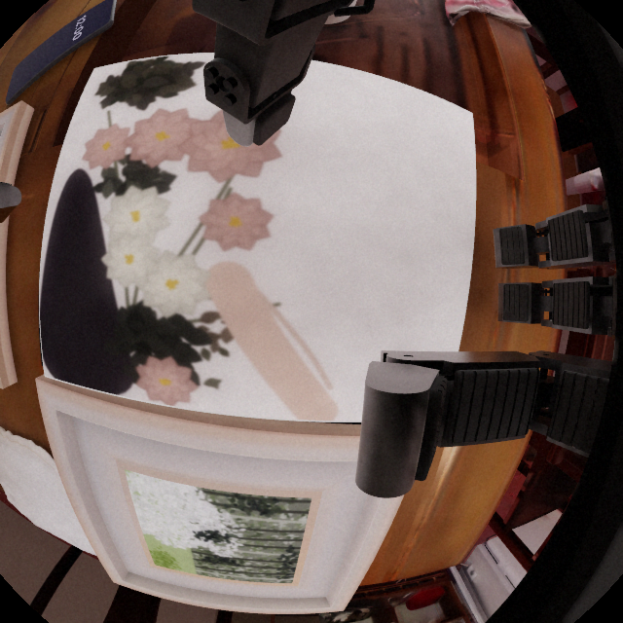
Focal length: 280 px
The surface at (x=442, y=104) has a depth from the camera of 128 millimetres.
Relative to the camera, the surface at (x=304, y=231) sits at a depth of 128 millimetres.
Between the surface at (x=117, y=276) and the surface at (x=521, y=375), the one that lies farther from the camera is the surface at (x=117, y=276).
